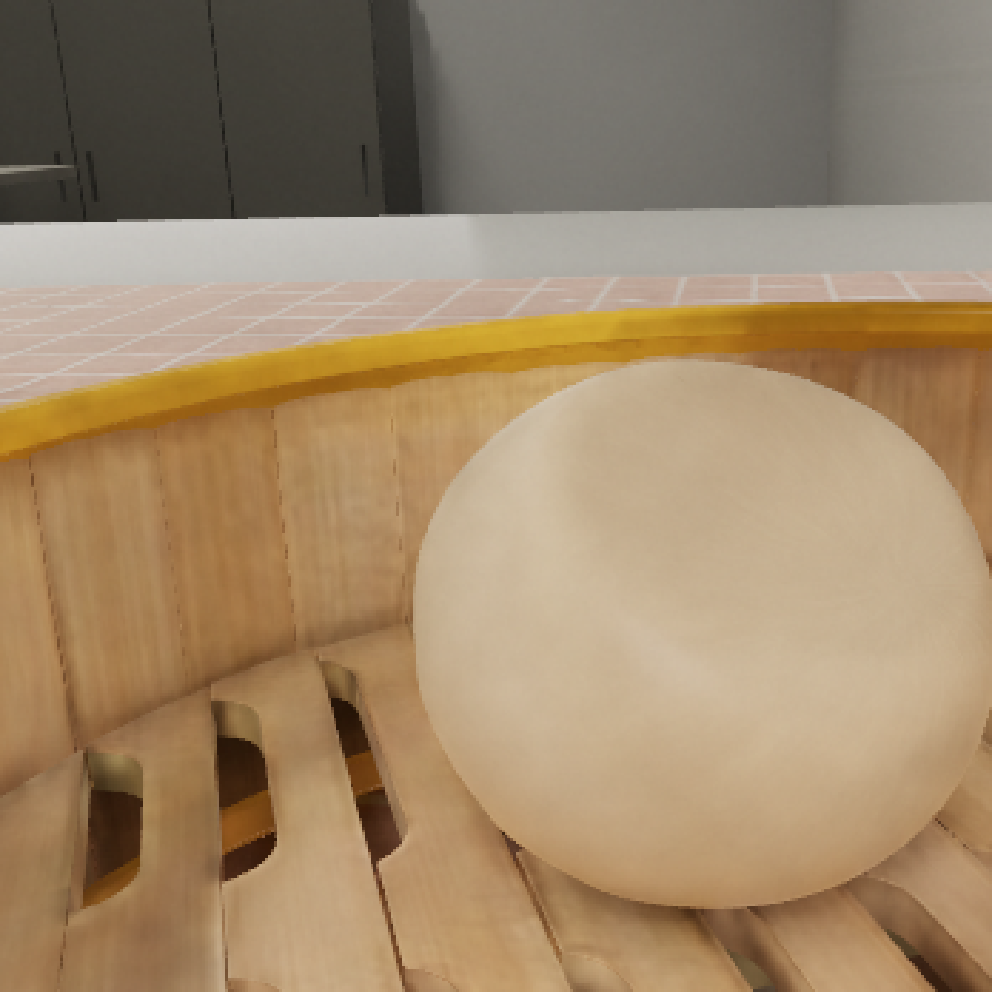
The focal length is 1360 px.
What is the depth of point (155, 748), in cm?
15.7
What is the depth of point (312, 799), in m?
0.143
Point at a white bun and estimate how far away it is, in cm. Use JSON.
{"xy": [722, 637], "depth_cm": 10.1}
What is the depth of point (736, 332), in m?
0.196
